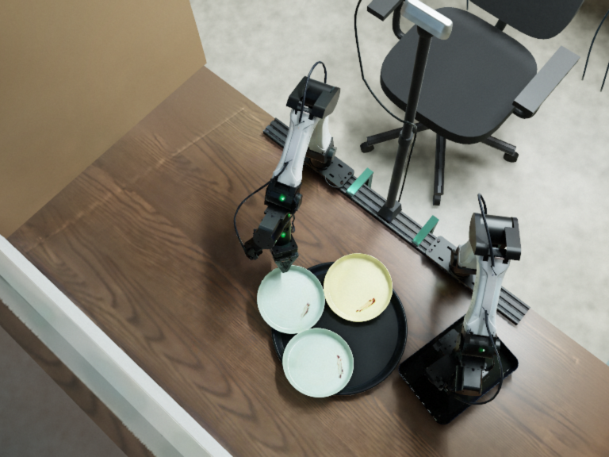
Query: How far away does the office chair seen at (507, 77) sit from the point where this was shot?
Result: Approx. 231 centimeters.
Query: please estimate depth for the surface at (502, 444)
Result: Approx. 164 centimeters.
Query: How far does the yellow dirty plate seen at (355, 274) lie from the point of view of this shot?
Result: Approx. 178 centimeters.
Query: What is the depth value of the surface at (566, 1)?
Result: Approx. 208 centimeters.
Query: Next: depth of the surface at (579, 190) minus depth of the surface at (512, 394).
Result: Approx. 98 centimeters.
